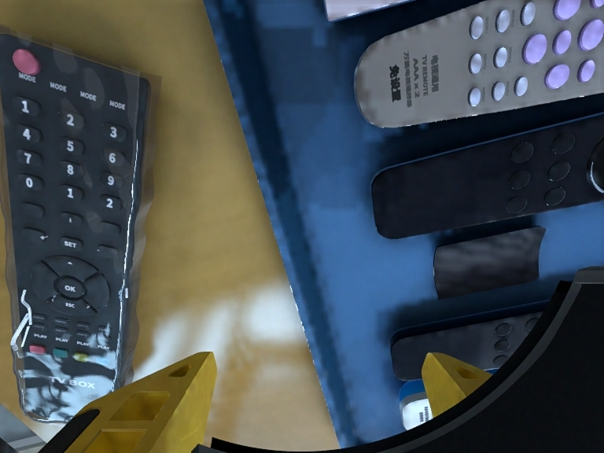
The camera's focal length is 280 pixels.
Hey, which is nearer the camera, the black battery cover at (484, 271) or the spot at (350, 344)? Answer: the black battery cover at (484, 271)
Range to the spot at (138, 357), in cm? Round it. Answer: 19 centimeters
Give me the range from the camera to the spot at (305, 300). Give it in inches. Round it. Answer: 6 inches
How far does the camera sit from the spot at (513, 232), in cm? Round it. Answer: 15 centimeters
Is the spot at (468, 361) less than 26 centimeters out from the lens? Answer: yes
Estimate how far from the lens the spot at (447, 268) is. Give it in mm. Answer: 162 millimeters
